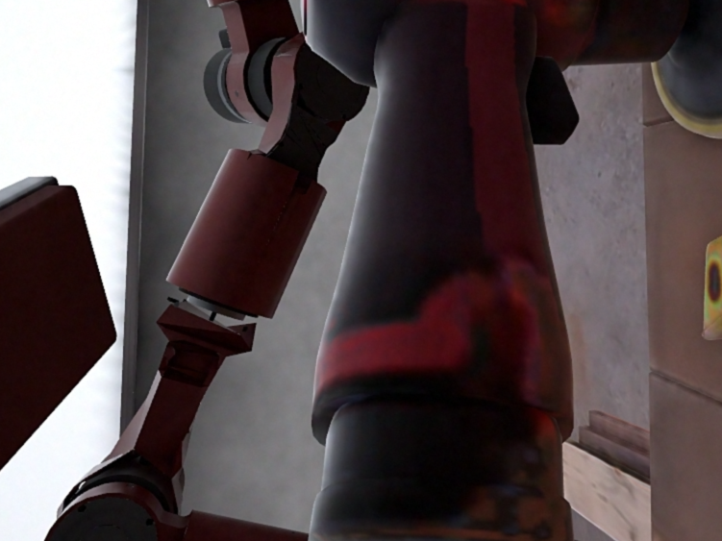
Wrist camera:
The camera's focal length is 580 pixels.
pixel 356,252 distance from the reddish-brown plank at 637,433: 61.9 centimetres
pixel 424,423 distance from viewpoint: 9.5 centimetres
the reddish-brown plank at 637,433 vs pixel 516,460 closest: Pixel 516,460
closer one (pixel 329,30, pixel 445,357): Pixel 445,357
